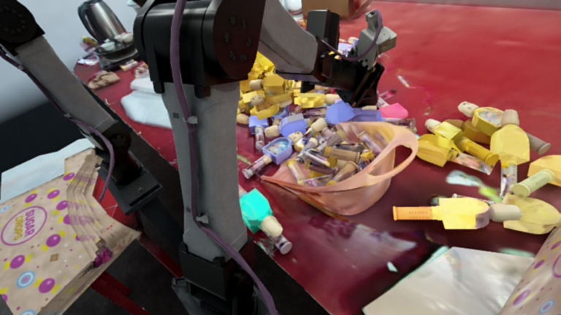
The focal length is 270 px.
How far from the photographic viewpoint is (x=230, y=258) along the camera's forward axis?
0.308 meters

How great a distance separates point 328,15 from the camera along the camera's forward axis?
47.6cm

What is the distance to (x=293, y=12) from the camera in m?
1.369

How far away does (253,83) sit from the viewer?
2.302 feet

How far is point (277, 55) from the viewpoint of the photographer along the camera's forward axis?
14.21 inches

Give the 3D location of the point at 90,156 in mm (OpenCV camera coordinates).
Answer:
(-704, -4, 1008)

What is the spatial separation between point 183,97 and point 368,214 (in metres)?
0.387

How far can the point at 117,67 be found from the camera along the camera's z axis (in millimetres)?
1276

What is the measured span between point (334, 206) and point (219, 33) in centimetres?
34.8

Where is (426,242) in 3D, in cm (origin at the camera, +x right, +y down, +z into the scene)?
(23.3, 13.6, 43.4)

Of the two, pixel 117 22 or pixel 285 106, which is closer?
pixel 285 106

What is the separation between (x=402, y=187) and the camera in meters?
0.517

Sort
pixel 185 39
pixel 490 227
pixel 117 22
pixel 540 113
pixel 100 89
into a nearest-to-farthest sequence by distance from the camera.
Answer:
pixel 185 39 < pixel 490 227 < pixel 540 113 < pixel 100 89 < pixel 117 22

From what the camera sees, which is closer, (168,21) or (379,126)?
(168,21)

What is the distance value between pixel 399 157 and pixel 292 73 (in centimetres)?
30.2

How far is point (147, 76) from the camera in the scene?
43.47 inches

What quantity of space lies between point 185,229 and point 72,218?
2.407 feet
